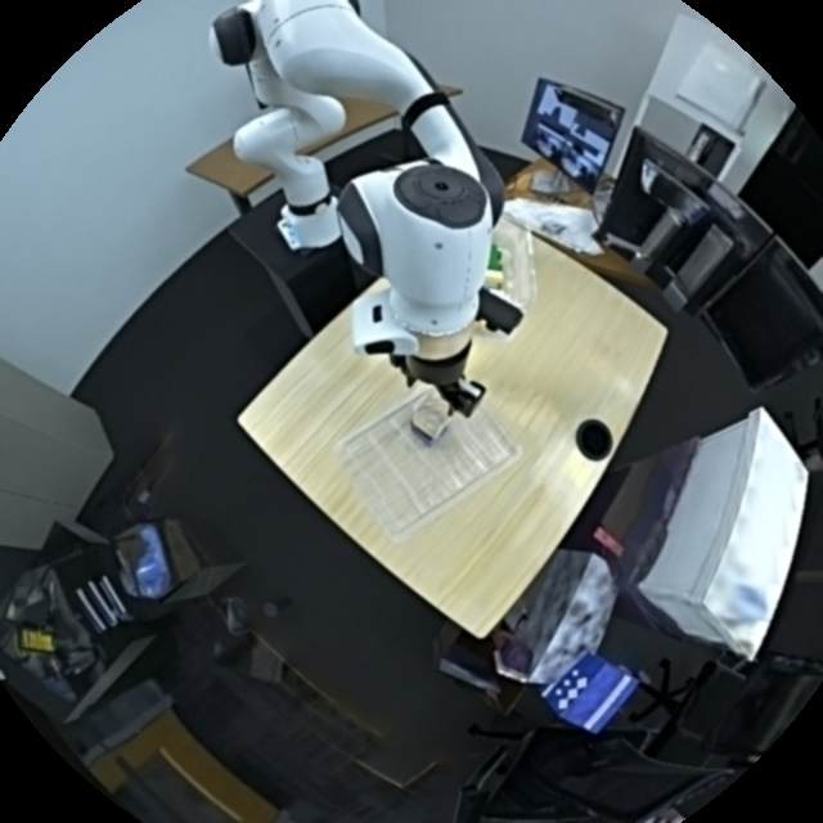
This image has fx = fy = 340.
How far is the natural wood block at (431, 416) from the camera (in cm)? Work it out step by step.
Actual size ≈ 6.0 cm
Opposite edges: (422, 430), (442, 402)
Size in the image = √((442 − 422)² + (430 − 402)²) = 34 px
Depth = focal length × actual size ÷ size in the image = 340 × 6.0 ÷ 34 = 60.0 cm
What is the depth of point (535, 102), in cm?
67.8
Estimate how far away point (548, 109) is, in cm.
67.4
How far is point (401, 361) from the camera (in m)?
0.486
